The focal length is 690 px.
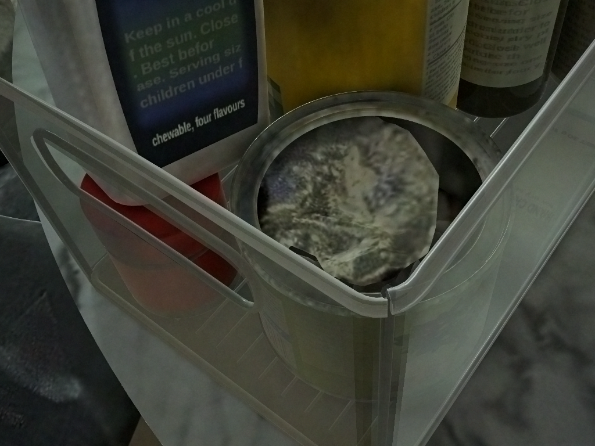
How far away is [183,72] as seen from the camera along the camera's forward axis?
0.200m

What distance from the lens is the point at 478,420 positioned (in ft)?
0.762

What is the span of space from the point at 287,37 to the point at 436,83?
5.7cm

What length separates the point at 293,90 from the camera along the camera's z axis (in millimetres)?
246

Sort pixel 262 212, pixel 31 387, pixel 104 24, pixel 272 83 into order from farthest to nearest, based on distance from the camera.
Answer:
pixel 31 387 → pixel 272 83 → pixel 262 212 → pixel 104 24

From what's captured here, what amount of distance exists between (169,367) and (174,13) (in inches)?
5.12

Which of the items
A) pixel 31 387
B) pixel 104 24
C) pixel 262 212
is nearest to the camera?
pixel 104 24

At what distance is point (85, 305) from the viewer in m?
0.274

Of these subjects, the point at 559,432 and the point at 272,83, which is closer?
the point at 559,432

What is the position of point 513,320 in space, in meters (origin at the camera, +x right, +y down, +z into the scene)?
(0.079, 0.036, 0.253)

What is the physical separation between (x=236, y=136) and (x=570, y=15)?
154 mm

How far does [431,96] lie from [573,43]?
3.30 inches

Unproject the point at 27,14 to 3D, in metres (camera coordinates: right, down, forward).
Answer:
(-0.075, -0.058, 0.192)

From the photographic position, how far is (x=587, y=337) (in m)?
0.246

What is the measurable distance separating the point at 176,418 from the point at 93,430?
13.25 inches

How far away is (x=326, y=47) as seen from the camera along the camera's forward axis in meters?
0.222

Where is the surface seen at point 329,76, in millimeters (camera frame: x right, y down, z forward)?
(11, -49, 232)

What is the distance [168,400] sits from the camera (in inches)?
9.74

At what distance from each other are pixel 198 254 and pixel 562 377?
0.132 metres

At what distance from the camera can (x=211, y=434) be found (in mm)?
238

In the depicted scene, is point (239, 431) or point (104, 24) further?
point (239, 431)

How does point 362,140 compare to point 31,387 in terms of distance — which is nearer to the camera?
point 362,140

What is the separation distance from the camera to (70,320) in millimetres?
614
